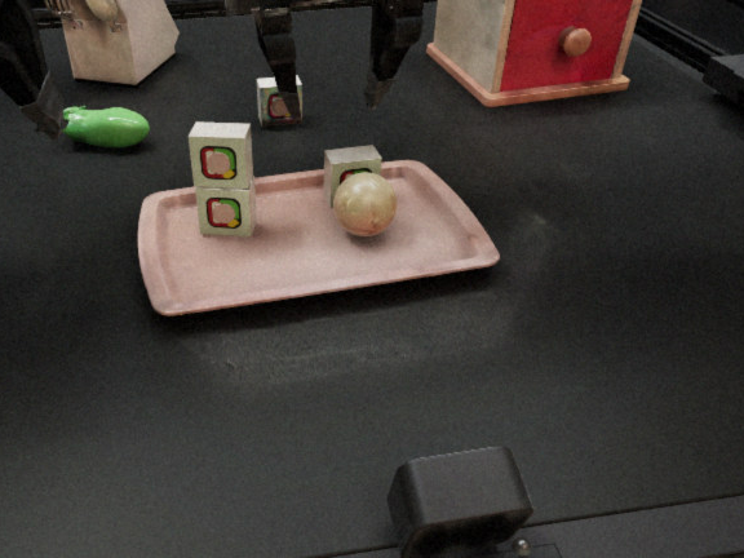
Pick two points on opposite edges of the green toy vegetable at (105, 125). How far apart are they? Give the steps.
Real size ≈ 3.2 cm
Opposite edges: (105, 146), (106, 108)
Size in the image = √((106 - 105)² + (146 - 108)²) = 38 px
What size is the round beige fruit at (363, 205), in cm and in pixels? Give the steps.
Real size ≈ 4.1 cm
Opposite edges: (342, 227), (387, 182)
Size in the image = √((387 - 342)² + (227 - 182)²) = 64 px
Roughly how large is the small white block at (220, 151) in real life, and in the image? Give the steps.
Real size ≈ 4.1 cm
Opposite edges: (220, 123), (220, 187)
Size in the image = 187 - 123 = 64 px
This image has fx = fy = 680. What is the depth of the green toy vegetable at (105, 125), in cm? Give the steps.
Distance from the camera = focal length × real size / size in the image = 680 × 3.2 / 38 = 57.3 cm
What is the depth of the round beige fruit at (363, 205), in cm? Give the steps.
Distance from the camera = focal length × real size / size in the image = 680 × 4.1 / 64 = 43.6 cm
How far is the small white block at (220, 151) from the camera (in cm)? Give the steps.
Distance from the camera = focal length × real size / size in the image = 680 × 4.1 / 64 = 43.6 cm
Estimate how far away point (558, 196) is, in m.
0.504
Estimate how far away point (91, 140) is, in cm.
57.0
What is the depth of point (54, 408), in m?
0.354
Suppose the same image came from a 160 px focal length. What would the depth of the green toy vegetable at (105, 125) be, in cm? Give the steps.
Distance from the camera = focal length × real size / size in the image = 160 × 3.2 / 38 = 13.5 cm
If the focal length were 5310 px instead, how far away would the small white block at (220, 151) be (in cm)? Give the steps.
Distance from the camera = focal length × real size / size in the image = 5310 × 4.1 / 64 = 340.2 cm
